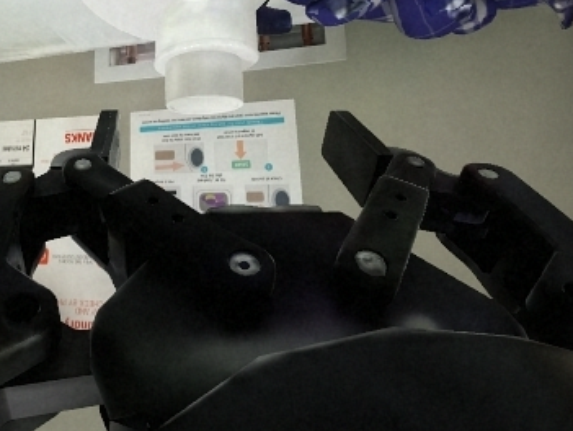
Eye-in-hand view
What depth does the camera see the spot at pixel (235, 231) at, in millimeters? 98
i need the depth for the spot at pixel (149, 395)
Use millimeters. 65
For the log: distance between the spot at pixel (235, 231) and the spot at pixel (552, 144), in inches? 39.2
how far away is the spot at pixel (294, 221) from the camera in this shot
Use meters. 0.104
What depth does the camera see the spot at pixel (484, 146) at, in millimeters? 941
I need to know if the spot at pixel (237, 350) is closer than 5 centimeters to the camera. nope
